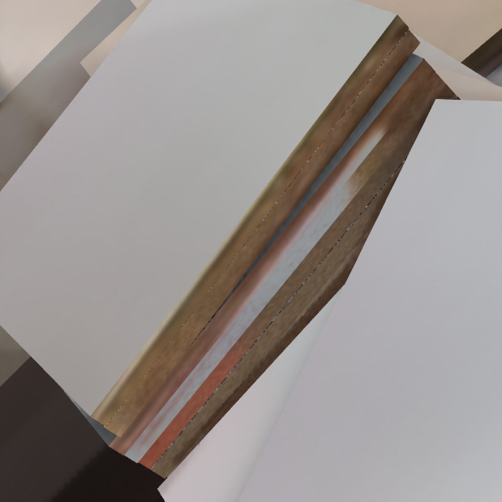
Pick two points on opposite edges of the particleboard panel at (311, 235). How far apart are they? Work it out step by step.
Physical size ≈ 27.6 cm
Opposite edges: (131, 459), (440, 77)
Apparent size = √((440 - 131)² + (459 - 77)²) = 491 px
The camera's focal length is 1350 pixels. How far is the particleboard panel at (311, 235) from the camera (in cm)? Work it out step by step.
Depth = focal length × physical size / apparent size = 1350 × 27.6 / 491 = 75.9 cm
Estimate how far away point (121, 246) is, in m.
0.791
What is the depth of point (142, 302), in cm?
74.9
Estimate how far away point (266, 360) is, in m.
0.781
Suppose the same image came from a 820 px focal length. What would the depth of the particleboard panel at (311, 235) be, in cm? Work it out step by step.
Depth = focal length × physical size / apparent size = 820 × 27.6 / 491 = 46.1 cm
